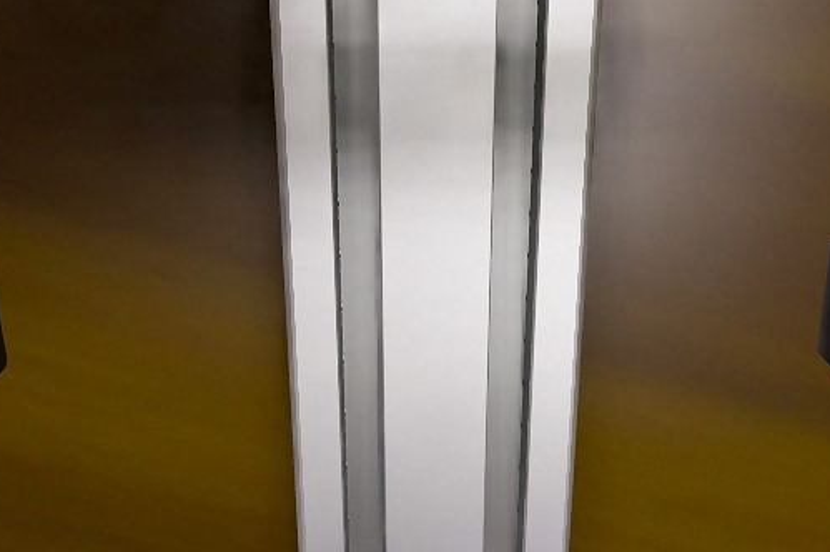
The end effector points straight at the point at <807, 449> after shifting 9.9 centimetres right and 8.6 centimetres down.
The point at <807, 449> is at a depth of 21.0 centimetres.
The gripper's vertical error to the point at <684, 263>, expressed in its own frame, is 3.5 centimetres down.
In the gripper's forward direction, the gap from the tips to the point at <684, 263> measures 10.4 centimetres.
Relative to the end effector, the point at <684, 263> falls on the right.
